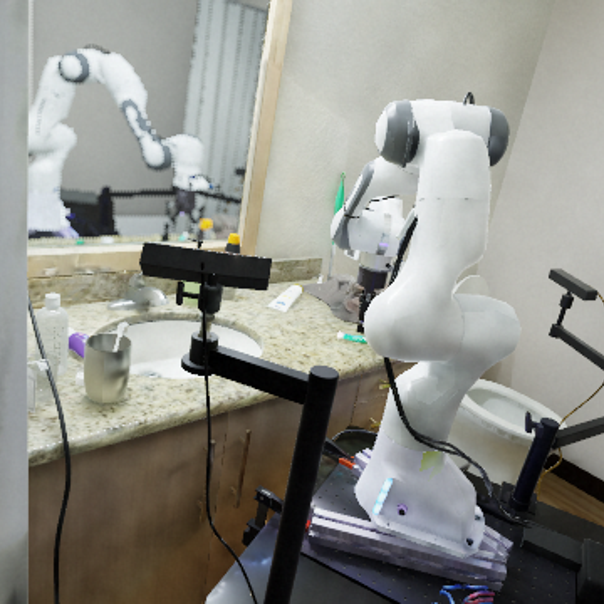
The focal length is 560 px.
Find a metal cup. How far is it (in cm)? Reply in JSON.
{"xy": [101, 366], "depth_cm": 98.9}
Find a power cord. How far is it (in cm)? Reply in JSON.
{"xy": [44, 359], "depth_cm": 95.9}
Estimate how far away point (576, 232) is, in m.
2.407
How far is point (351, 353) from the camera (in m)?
1.426
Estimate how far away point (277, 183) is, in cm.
174.0
